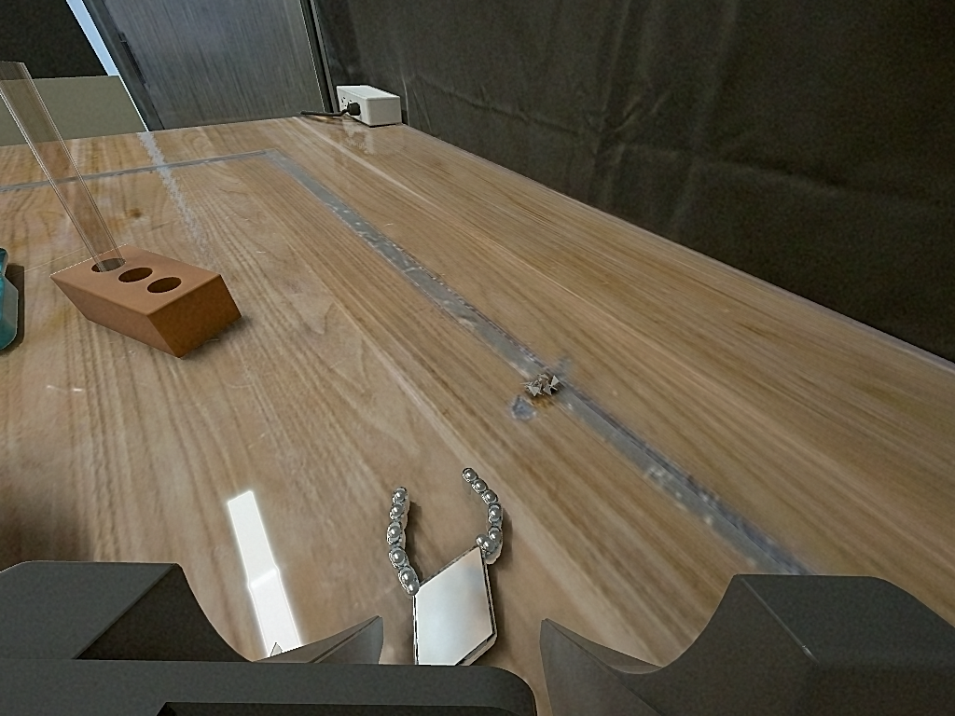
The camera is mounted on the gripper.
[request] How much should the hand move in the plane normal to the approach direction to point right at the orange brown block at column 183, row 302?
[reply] 7.4 inches to the left / 4.0 inches up
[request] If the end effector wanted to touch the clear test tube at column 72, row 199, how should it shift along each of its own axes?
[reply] 9.8 inches to the left / 6.5 inches up / 5.9 inches forward
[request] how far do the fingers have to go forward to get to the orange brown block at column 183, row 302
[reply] approximately 5.6 inches
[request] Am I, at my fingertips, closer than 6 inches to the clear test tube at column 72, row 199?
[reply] no
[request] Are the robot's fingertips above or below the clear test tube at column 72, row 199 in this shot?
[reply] below
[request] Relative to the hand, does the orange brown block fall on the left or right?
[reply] left
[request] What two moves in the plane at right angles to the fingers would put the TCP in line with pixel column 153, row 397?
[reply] 7.6 inches to the left / 1.8 inches up
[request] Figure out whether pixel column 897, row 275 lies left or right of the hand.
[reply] right
